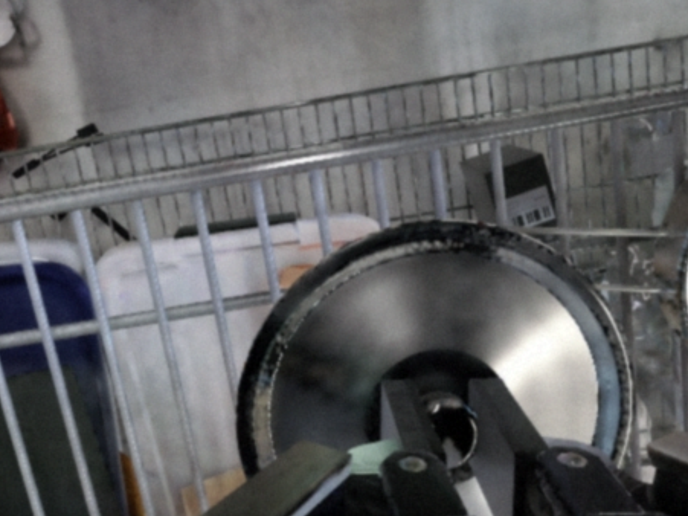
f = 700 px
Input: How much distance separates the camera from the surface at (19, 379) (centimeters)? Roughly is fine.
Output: ~63 cm
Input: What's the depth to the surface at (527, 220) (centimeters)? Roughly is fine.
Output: ~72 cm
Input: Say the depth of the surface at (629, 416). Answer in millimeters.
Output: ~174 mm
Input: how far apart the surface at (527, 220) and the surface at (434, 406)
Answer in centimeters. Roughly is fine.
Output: ~59 cm
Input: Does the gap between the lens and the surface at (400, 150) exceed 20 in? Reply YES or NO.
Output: NO
